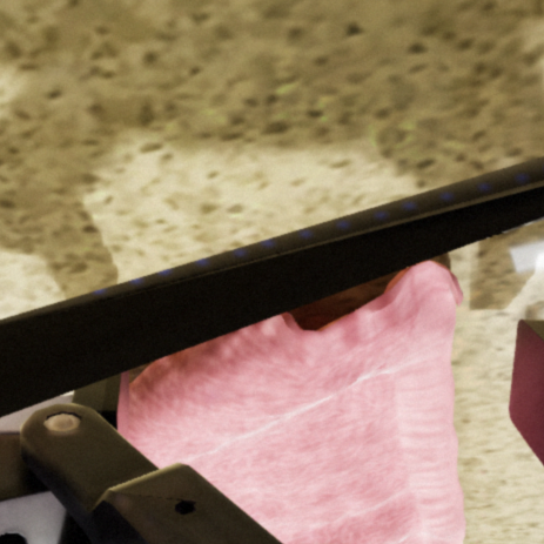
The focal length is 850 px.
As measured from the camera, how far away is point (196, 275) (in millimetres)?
29

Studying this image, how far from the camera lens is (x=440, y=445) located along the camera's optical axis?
229 millimetres

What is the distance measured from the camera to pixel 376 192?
14.9cm

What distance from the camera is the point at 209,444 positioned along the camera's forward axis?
0.192 meters

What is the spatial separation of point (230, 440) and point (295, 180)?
0.073 m

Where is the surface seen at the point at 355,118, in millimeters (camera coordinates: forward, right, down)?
(133, 13, -24)

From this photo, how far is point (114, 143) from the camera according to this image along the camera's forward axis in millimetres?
133

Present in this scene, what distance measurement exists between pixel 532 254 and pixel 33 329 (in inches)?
5.96

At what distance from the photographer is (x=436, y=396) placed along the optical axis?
0.673ft

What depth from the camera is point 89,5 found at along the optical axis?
11.1 cm

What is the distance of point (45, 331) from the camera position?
28 mm

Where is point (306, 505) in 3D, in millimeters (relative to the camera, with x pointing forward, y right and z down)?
(244, 9, 64)

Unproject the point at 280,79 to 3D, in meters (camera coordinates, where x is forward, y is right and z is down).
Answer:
(0.125, 0.001, -0.029)

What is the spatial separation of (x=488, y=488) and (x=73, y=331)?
0.839 ft

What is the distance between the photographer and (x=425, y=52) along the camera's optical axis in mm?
124

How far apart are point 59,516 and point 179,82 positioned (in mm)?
63

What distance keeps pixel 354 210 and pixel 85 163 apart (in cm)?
4.9
